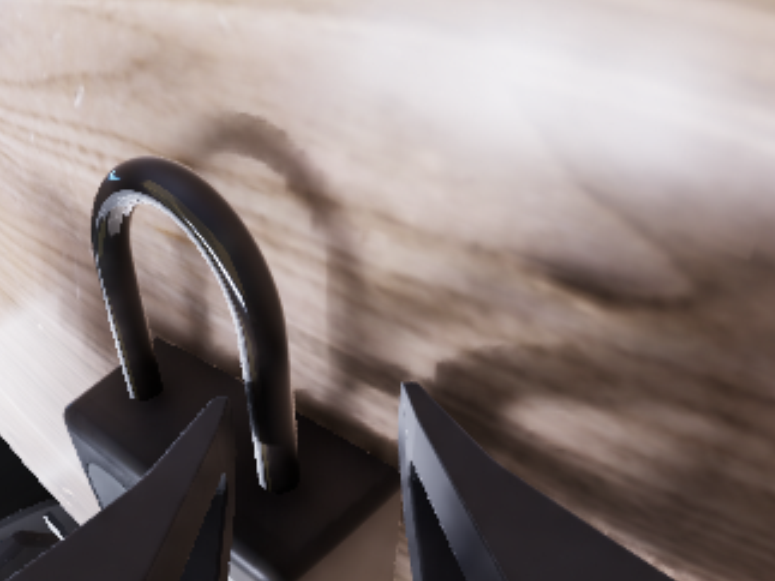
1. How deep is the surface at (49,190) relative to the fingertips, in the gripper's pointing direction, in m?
The surface at (49,190): 0.097 meters.
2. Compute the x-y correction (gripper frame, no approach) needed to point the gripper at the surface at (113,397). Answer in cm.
You'd move 5.3 centimeters left and 2.8 centimeters down.
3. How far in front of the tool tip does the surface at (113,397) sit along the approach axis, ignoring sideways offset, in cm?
Still 3.3 centimeters.
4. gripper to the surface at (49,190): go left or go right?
My answer: left.
